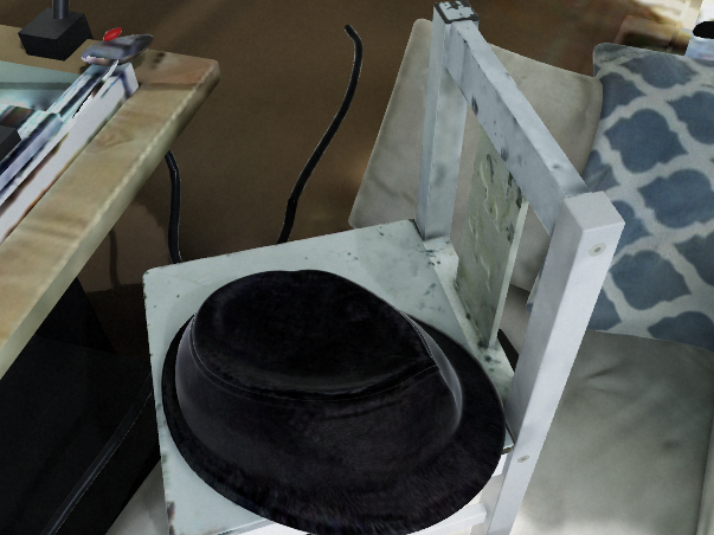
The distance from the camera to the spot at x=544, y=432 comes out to 602 millimeters.
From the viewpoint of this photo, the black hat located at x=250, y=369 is 533 millimeters away.
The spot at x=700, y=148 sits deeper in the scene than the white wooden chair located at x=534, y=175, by 407 millimeters.
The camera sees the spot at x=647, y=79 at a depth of 949 millimeters.
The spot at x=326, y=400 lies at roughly 505 millimeters from the camera.
